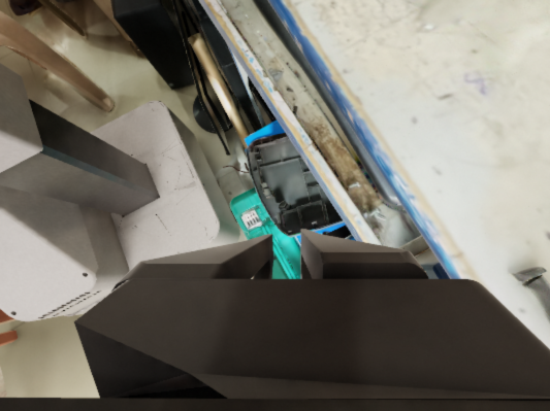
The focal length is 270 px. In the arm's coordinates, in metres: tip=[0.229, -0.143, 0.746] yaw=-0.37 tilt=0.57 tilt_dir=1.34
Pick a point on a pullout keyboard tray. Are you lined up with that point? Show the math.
Pullout keyboard tray: at (240, 18)
Where the gripper would land: (318, 262)
Gap right in the image ≈ -0.064 m
Gap up in the image ≈ 0.243 m
Image right, in the arm's axes = (cos(yaw), sin(yaw)) = (cos(-0.37), sin(-0.37)) = (0.932, -0.362)
Image up, in the arm's axes = (-sin(yaw), cos(yaw)) = (0.362, 0.932)
Move = gap right × image right + gap up × image up = -0.064 × (0.932, -0.362) + 0.243 × (0.362, 0.932) = (0.028, 0.250) m
Target = tip + move = (0.229, -0.143) + (0.028, 0.250) = (0.257, 0.107) m
Length of the move = √(0.028² + 0.250²) = 0.252 m
Lined up (within 0.02 m)? 0.252 ≥ 0.02, so no
